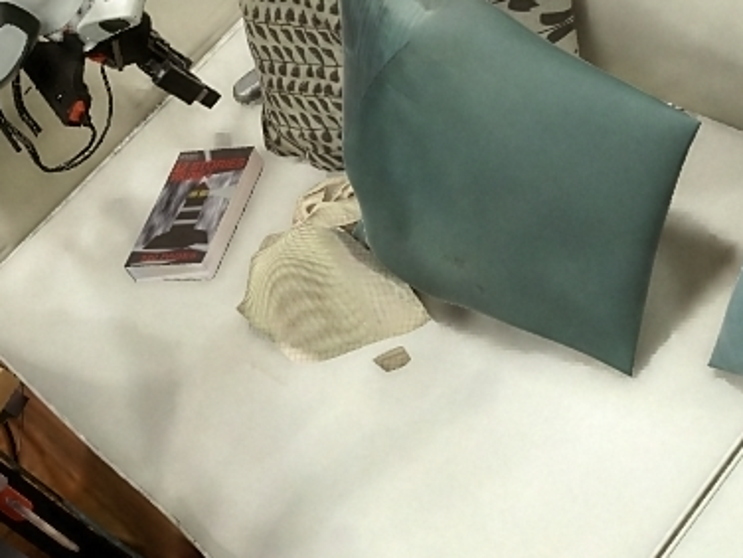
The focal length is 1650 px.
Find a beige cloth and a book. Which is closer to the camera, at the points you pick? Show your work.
Beige cloth: pixel (289, 285), depth ≈ 169.0 cm
Book: pixel (202, 186), depth ≈ 187.3 cm
Depths: 169.0 < 187.3
Closer: beige cloth
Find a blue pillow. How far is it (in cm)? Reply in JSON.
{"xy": [560, 188], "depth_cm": 144.3}
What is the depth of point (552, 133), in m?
1.434
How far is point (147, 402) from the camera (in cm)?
172.6
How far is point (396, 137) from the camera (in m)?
1.502
